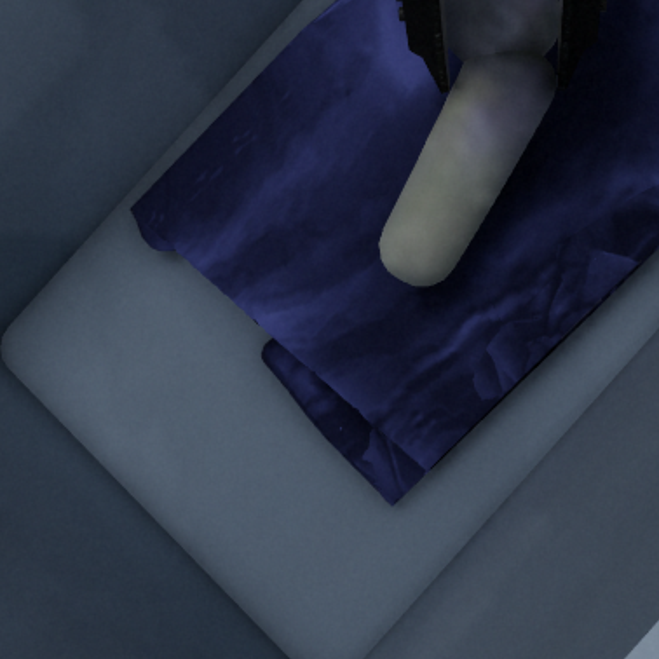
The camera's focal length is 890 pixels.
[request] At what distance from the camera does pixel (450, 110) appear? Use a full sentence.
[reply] Pixel (450, 110) has a depth from the camera of 0.369 m.
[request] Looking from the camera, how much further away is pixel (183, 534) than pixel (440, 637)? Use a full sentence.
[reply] The distance from the camera to pixel (183, 534) exceeds that to pixel (440, 637) by 0.198 m.
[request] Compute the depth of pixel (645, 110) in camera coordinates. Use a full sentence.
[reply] From the look of it, pixel (645, 110) is 0.421 m from the camera.
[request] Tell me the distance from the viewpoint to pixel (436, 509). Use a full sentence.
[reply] From the viewpoint of this photo, pixel (436, 509) is 0.439 m away.
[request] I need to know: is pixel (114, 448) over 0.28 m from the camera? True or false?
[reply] True
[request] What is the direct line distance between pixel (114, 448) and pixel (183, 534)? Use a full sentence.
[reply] The actual distance between pixel (114, 448) and pixel (183, 534) is close to 0.060 m.
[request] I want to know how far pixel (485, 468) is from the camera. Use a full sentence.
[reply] The camera sees pixel (485, 468) at a depth of 0.436 m.
